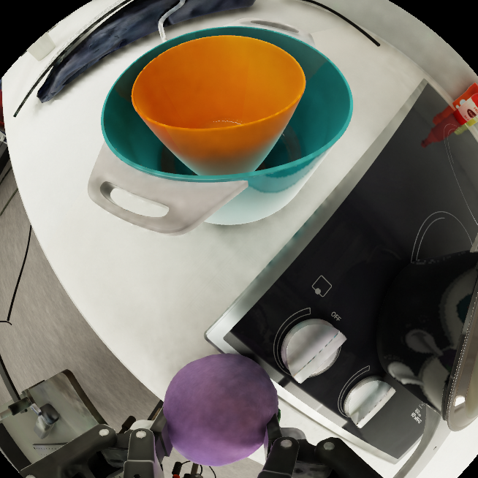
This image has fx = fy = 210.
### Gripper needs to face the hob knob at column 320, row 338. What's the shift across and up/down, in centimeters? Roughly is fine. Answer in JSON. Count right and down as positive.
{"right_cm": 6, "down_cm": -5}

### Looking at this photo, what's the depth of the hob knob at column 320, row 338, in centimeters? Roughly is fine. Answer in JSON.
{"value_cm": 12}

